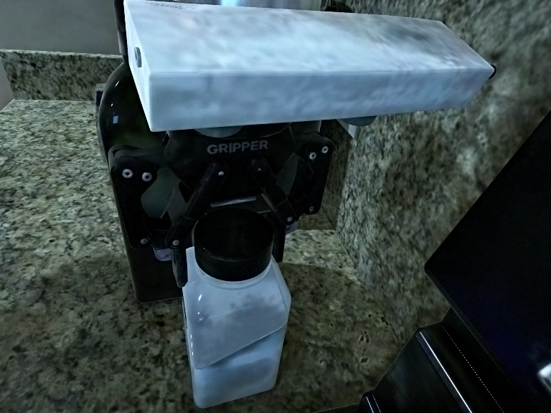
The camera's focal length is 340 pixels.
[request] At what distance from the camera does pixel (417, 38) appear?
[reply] Around 13.2 centimetres.
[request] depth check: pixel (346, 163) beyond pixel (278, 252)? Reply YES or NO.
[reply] YES.
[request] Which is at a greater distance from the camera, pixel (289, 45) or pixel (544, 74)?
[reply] Pixel (544, 74).
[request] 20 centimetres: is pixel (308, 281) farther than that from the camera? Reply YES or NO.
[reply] YES.
